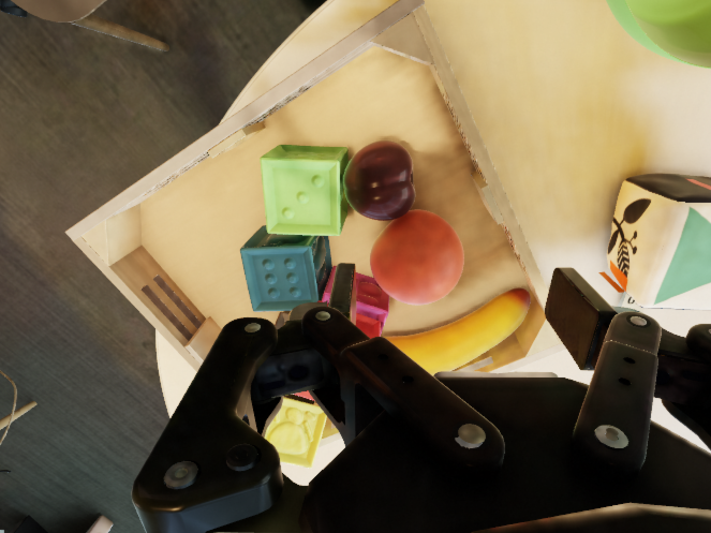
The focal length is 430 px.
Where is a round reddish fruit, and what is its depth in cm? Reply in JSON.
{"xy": [425, 271], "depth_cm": 30.4}
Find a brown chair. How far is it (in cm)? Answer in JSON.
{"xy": [69, 13], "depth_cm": 83.8}
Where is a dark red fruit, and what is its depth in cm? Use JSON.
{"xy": [378, 176], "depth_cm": 29.6}
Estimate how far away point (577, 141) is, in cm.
32.9
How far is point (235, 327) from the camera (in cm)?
11.4
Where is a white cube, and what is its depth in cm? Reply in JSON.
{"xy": [684, 223], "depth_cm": 27.4}
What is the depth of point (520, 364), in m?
0.365
